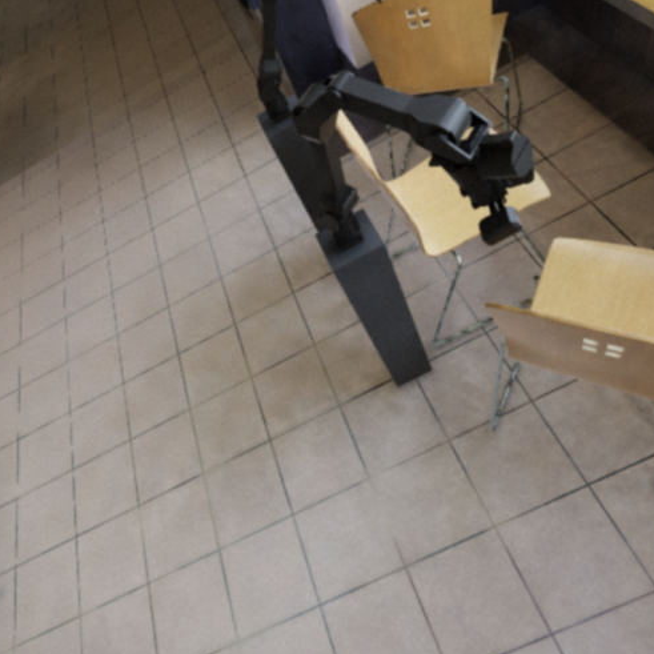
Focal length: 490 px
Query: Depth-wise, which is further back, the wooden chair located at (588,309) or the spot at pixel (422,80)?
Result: The spot at pixel (422,80)
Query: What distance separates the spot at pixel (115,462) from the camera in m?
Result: 2.05 m
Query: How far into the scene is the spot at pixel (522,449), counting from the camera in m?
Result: 1.53 m
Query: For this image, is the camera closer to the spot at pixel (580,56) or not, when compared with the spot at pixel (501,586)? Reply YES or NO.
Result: NO
